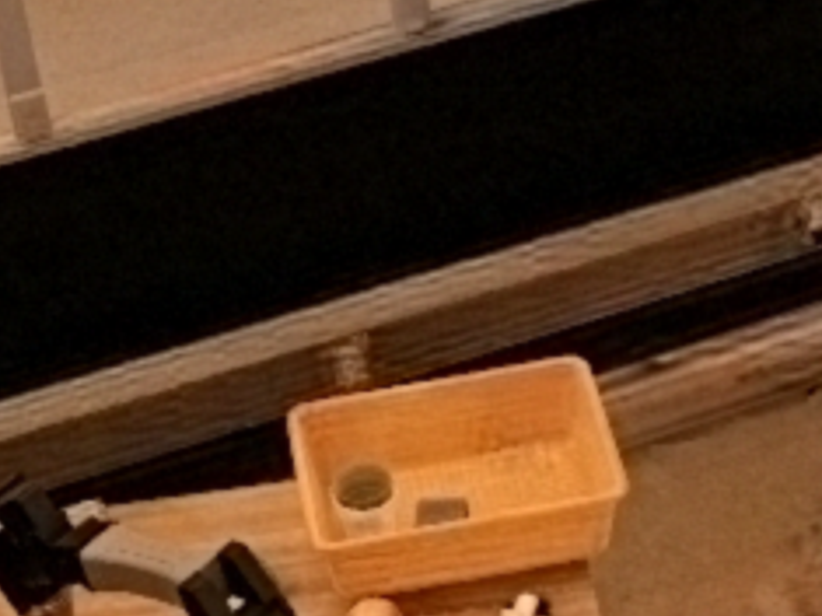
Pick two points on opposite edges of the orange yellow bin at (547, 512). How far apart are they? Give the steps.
True span ~ 41.0 cm
Edge pixels: (301, 507), (615, 449)
Span in the image = sqrt((615 - 301)**2 + (507 - 449)**2) = 319 px
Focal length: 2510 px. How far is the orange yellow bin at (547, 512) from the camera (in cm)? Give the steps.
Depth = focal length * true span / span in the image = 2510 * 41.0 / 319 = 322.6 cm
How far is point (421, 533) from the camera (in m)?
3.139
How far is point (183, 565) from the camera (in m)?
2.732
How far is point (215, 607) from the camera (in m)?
2.690
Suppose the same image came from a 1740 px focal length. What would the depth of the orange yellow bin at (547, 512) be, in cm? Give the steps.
Depth = focal length * true span / span in the image = 1740 * 41.0 / 319 = 223.6 cm
